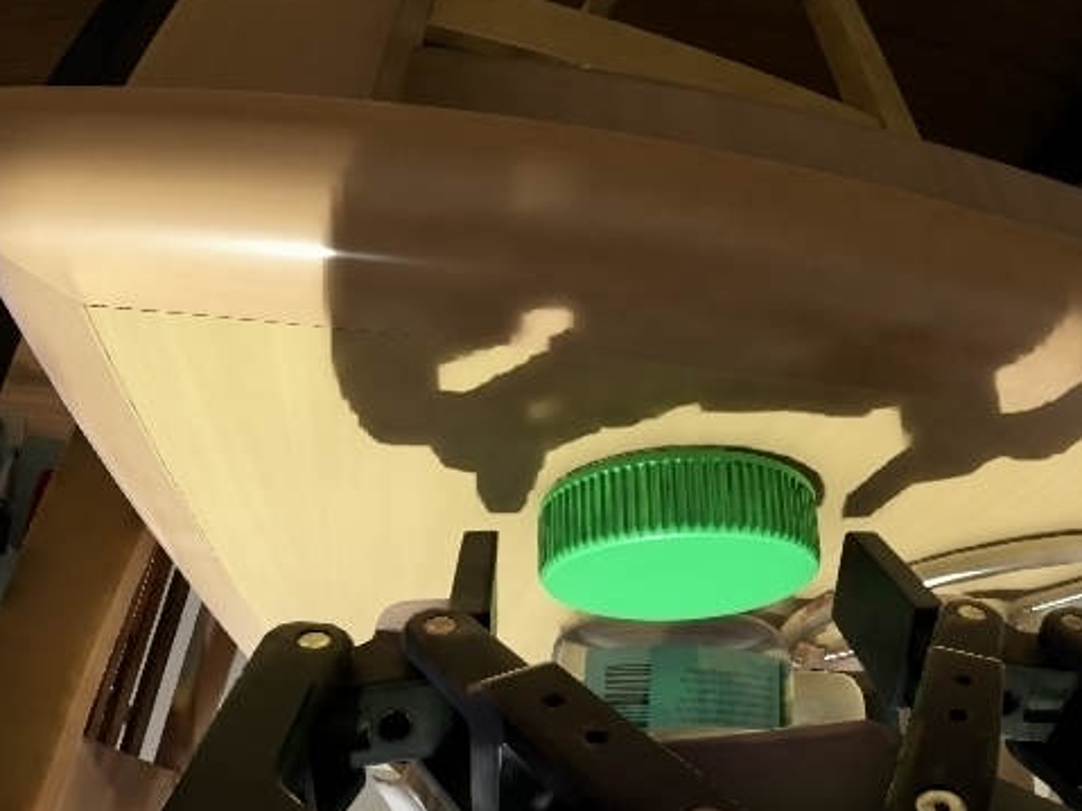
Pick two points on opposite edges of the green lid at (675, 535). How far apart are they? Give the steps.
Real span ≈ 5.6 cm
Edges: (538, 535), (819, 535)
Apparent span = 819 − 538 = 281 px
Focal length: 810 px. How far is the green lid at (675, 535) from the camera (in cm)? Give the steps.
Depth = focal length × real span ÷ apparent span = 810 × 5.6 ÷ 281 = 16.1 cm
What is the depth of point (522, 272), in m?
0.110
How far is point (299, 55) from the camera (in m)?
0.134
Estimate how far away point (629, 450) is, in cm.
15.1
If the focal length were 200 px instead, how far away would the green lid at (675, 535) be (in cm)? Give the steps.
Depth = focal length × real span ÷ apparent span = 200 × 5.6 ÷ 281 = 4.0 cm
